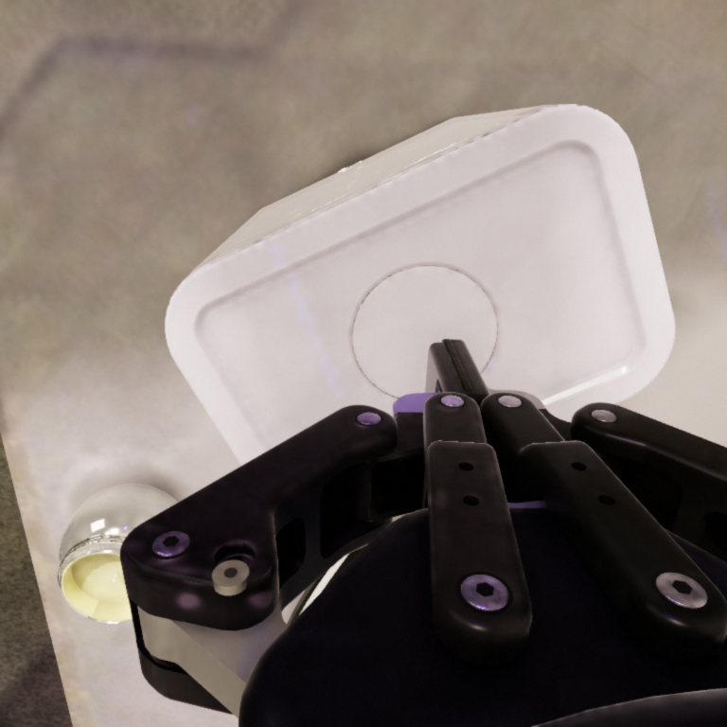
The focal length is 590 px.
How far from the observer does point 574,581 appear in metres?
0.084

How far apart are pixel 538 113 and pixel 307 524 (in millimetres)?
134

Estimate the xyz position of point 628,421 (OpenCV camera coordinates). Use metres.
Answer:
(0.054, 0.012, 0.121)

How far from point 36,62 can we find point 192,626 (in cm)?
32.4

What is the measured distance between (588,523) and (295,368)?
13.1cm

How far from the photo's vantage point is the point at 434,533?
0.276ft

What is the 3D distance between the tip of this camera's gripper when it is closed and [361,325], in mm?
37

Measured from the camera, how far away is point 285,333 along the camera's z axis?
19.7cm

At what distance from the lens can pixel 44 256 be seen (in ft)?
1.124

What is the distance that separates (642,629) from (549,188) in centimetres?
14.1

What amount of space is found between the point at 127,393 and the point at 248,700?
34.2 centimetres

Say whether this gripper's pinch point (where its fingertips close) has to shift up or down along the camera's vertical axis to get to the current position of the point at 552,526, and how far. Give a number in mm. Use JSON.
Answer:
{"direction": "down", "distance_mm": 24}

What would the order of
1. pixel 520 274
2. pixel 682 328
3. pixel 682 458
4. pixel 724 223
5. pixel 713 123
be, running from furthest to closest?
pixel 682 328, pixel 724 223, pixel 713 123, pixel 520 274, pixel 682 458

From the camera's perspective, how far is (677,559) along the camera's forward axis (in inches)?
3.11

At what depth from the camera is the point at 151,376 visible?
37.7 cm

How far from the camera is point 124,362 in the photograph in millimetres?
372

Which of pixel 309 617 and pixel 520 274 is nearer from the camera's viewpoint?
pixel 309 617

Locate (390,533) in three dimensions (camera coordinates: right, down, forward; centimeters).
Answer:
(0.4, 2.7, 9.3)

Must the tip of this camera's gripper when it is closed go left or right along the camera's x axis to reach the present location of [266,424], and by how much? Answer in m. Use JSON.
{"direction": "left", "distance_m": 0.058}

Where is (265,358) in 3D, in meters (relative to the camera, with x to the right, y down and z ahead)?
(-0.033, -0.002, 0.200)

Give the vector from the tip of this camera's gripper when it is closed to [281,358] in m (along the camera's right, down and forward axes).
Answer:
(-0.051, -0.004, 0.028)

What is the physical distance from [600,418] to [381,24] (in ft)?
0.862

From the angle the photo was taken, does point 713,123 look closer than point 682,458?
No

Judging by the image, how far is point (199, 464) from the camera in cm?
40.5

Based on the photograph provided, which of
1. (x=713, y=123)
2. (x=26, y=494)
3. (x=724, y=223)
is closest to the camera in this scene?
(x=713, y=123)

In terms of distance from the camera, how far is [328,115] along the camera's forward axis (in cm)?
31.9

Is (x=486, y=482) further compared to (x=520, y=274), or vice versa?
(x=520, y=274)
